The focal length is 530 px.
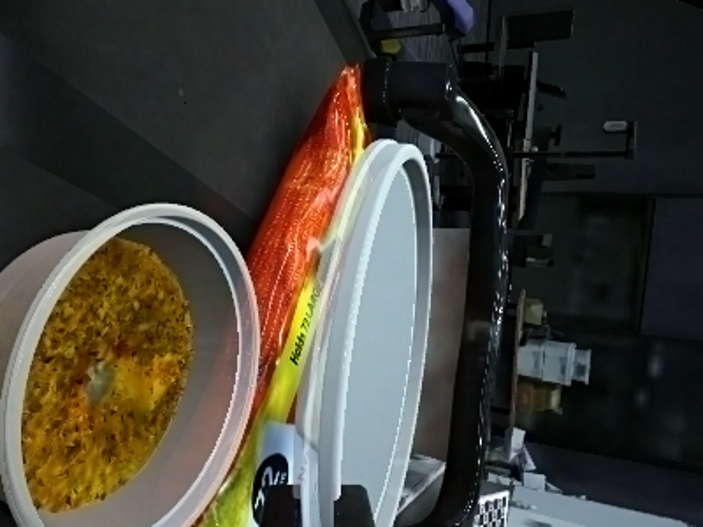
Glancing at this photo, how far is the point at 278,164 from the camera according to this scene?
1.038 feet

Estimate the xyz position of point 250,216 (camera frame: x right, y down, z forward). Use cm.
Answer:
(-5.6, -2.5, 29.0)

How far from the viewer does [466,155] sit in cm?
48.8

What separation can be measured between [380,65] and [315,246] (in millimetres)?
228

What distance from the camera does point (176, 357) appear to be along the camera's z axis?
217 mm

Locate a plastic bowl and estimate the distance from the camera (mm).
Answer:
[222,359], 225 mm

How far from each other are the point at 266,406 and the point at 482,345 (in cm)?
26.3

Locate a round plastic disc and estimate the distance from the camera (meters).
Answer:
(366,368), 0.133 meters

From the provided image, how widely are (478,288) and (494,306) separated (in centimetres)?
2.0

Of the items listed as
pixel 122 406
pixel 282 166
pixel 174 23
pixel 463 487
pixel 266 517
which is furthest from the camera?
pixel 463 487

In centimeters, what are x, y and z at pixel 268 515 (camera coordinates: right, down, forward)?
(-1.5, 4.5, 9.1)

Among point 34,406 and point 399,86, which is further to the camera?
point 399,86

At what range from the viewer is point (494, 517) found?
3.346 ft

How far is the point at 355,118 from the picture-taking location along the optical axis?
0.323 m

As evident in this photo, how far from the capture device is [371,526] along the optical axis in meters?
0.089

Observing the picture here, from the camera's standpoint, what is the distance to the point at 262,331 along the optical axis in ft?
0.807

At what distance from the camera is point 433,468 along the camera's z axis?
3.028ft

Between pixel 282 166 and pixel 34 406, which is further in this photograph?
pixel 282 166

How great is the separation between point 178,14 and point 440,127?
0.281 metres
